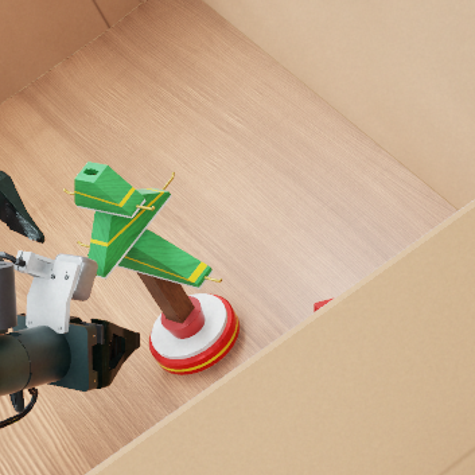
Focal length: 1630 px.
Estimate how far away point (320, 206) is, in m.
2.018
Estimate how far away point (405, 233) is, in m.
1.927
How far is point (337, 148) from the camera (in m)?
2.079
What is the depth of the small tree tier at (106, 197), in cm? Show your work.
Actual size ≈ 7.2 cm
Edges: (78, 173), (129, 217)
Size in pixels = sqrt((129 - 78)^2 + (217 - 173)^2) = 67 px
Distance = focal length * actual size / size in pixels = 1630 * 7.2 / 67 = 175.2 cm
